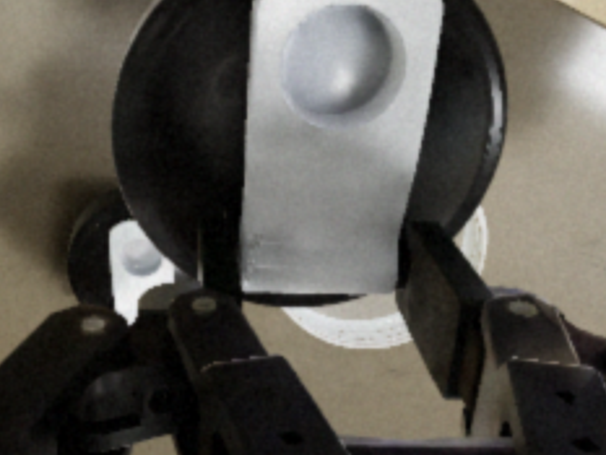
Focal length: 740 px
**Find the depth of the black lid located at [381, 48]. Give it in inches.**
5.9

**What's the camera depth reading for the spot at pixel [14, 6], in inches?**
14.6

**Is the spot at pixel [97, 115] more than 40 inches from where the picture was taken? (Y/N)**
N.

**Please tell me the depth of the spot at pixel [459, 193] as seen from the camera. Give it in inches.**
7.3

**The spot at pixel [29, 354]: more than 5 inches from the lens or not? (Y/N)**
N.

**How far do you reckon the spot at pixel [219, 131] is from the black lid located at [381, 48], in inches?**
1.5

